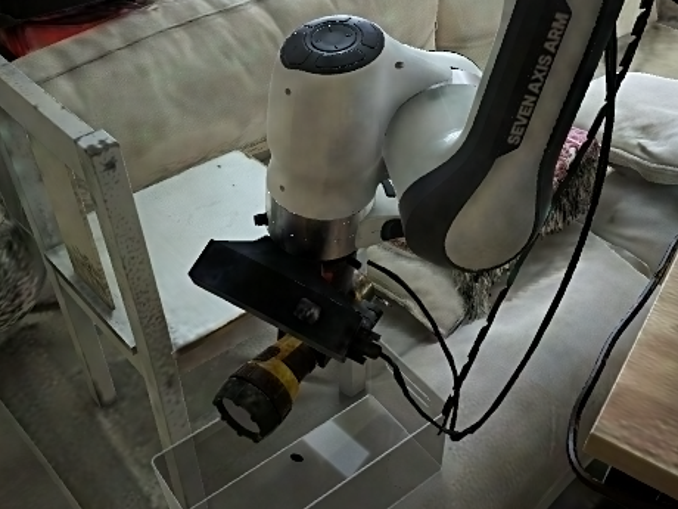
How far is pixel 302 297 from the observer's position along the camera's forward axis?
58.6 centimetres

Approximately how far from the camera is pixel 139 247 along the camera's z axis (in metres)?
0.671

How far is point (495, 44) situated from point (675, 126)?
3.561 ft

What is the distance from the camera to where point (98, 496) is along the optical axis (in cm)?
97.5

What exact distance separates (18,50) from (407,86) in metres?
0.772

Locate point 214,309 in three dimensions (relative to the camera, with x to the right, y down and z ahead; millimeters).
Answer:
(-131, 57, 810)

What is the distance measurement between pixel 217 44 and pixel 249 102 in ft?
0.318

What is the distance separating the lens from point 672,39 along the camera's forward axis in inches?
78.55

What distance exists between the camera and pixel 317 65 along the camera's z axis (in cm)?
49.9

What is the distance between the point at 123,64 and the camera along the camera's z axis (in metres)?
1.056

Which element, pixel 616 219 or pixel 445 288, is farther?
pixel 616 219

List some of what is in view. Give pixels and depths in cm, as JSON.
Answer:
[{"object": "white wooden chair", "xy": [152, 248], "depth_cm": 88.8}]

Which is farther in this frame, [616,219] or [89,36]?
[616,219]

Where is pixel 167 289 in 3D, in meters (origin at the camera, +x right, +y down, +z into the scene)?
(-0.186, 0.038, 0.834)

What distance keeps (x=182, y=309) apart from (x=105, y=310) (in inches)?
3.17

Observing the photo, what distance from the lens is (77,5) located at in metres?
1.088

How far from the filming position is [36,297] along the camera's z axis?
1071 mm

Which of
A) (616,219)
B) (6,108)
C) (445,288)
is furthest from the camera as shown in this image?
(616,219)
